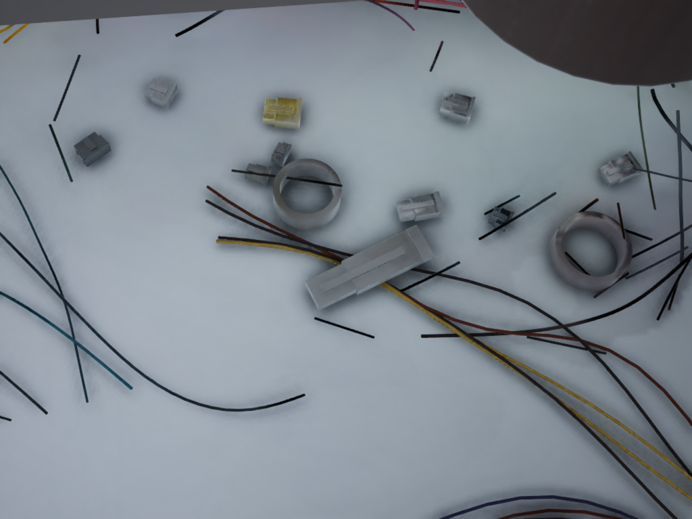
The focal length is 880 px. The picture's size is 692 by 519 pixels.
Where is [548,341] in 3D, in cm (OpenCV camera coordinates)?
(12.9, 5.2, 56.0)

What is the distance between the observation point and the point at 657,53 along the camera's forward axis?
0.20 m

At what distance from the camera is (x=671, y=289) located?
0.57 meters

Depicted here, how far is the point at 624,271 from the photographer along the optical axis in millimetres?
564

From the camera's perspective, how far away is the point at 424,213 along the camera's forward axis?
22.90 inches

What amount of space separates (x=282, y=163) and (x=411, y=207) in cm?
9.2

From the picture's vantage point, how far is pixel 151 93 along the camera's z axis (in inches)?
23.91

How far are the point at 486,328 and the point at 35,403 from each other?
27.9cm

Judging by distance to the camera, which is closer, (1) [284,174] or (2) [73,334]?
(2) [73,334]

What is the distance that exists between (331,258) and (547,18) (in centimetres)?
38.0

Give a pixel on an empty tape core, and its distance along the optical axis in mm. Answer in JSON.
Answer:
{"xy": [309, 165], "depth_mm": 582}

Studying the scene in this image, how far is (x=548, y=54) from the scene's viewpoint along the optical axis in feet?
0.68

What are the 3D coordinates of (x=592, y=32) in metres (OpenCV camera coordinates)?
(0.055, -0.051, 0.196)

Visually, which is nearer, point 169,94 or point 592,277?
point 592,277

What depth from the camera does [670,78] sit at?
8.25 inches

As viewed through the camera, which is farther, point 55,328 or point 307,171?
point 307,171

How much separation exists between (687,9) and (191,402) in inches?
16.11

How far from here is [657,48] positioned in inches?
7.78

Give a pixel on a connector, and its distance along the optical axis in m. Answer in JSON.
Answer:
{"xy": [392, 253], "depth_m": 0.561}
